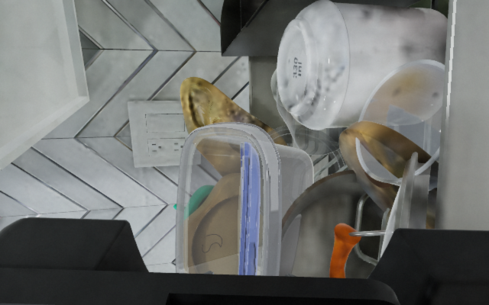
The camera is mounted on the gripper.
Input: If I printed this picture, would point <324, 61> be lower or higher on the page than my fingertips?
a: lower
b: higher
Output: b: higher
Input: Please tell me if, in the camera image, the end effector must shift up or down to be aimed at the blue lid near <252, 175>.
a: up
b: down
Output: a: up
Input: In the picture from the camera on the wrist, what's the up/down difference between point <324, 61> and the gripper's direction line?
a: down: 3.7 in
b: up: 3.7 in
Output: b: up: 3.7 in
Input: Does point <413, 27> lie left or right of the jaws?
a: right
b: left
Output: a: right
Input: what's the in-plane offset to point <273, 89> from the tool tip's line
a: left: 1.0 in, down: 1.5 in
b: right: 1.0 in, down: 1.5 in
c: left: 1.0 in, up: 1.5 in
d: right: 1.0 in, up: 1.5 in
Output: d: right: 1.0 in, up: 1.5 in
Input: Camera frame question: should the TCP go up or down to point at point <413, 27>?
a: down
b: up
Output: b: up
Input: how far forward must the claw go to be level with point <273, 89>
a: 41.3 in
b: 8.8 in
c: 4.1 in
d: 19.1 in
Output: b: 8.8 in
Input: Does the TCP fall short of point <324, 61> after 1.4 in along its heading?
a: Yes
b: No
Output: a: Yes
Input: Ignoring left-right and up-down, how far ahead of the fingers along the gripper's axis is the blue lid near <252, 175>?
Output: 0.7 in
